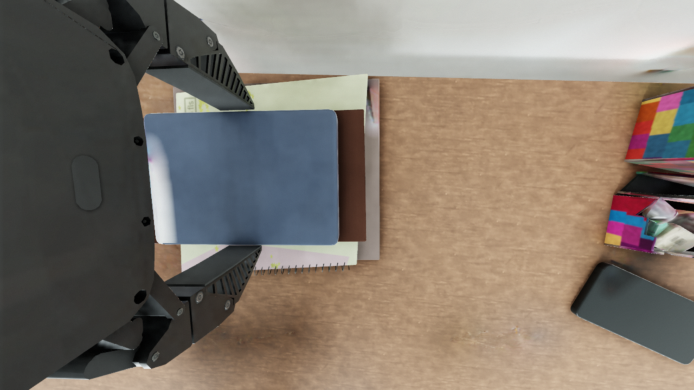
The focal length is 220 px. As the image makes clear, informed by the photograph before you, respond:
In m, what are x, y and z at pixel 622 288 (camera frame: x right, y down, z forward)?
(0.312, 0.106, 0.247)

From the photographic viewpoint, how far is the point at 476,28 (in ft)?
0.664

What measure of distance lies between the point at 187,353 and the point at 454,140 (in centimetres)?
43.7

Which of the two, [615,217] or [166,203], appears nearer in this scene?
[166,203]

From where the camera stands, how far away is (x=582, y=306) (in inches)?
9.89

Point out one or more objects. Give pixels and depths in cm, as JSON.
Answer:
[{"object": "blue-grey rectangular slab", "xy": [277, 176], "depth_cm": 16.7}, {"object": "black phone", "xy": [596, 304], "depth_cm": 25.0}, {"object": "white eraser", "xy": [672, 236], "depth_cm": 21.1}]

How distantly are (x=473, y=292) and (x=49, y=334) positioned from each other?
32.1cm

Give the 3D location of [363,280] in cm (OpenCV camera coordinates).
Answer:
(2.1, 10.7, 27.0)

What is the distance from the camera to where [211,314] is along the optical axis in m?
0.117

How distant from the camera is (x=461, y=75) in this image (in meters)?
0.296

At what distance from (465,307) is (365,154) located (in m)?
0.224

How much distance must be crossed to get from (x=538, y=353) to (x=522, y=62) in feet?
1.162

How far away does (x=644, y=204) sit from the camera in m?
0.218

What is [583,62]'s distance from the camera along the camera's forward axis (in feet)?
0.819

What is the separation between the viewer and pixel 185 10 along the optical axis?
10.3 centimetres

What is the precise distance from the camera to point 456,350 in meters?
0.274

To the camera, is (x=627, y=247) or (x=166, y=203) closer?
(x=166, y=203)

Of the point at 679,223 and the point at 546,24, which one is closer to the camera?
the point at 546,24
